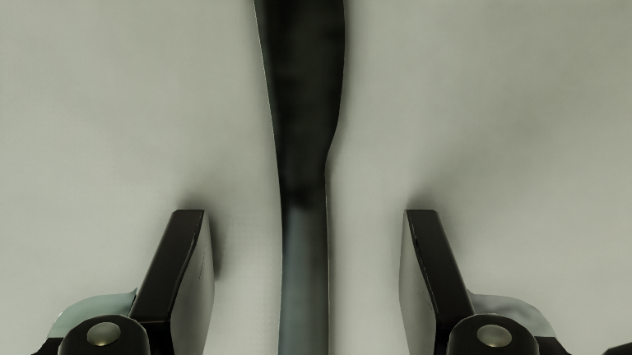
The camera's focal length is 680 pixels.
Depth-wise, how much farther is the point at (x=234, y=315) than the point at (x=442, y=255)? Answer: 0.032 metres
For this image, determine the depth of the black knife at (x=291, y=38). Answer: 0.114 metres
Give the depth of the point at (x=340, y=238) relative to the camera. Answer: 0.138 metres
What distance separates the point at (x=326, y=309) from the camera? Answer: 0.141 metres
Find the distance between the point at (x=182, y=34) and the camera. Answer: 0.117 metres
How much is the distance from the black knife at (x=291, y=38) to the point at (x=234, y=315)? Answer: 0.065 metres
